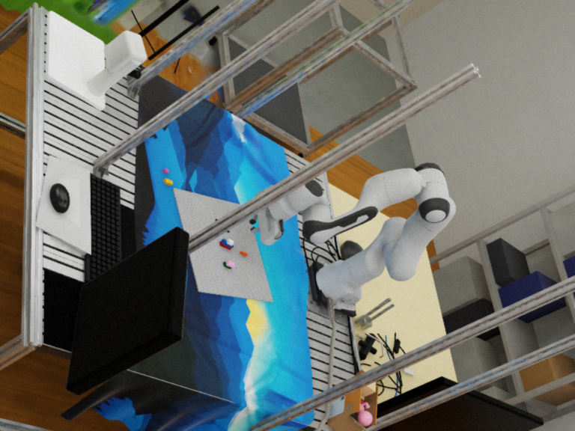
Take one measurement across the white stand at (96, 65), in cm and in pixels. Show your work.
Physical span: about 30.3 cm
Endpoints: (46, 53), (140, 77)
Span in pixels = sqrt((140 - 46)^2 + (77 - 53)^2) = 97 px
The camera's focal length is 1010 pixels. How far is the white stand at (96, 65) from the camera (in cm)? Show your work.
Distance = focal length * physical span / span in pixels = 1010 * 30.3 / 97 = 315.5 cm
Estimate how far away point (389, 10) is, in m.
3.547
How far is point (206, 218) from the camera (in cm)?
346.9
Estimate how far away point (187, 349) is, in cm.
309.0
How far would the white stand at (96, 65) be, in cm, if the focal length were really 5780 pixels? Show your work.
Distance = focal length * physical span / span in pixels = 5780 * 30.3 / 97 = 1805.5 cm
